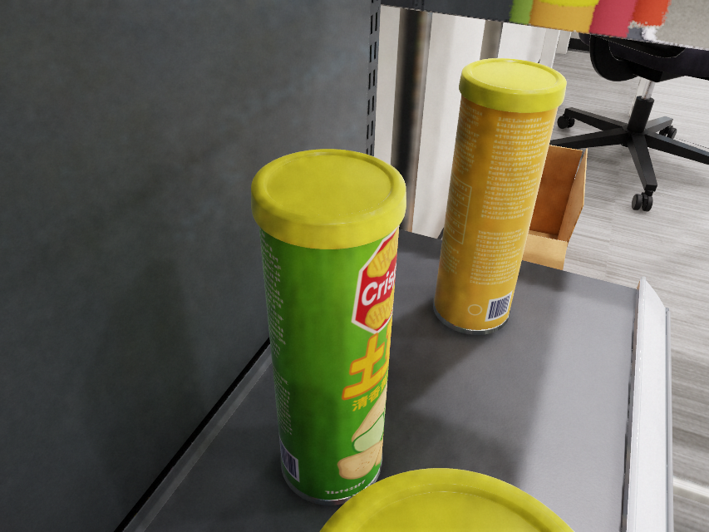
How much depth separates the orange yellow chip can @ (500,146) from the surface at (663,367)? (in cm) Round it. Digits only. 9
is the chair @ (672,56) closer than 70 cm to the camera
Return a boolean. False
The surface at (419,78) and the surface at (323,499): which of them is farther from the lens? surface at (419,78)
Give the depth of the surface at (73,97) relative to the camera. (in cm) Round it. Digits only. 24
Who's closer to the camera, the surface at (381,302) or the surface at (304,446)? surface at (381,302)
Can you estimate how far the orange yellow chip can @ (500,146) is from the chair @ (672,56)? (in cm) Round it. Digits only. 129
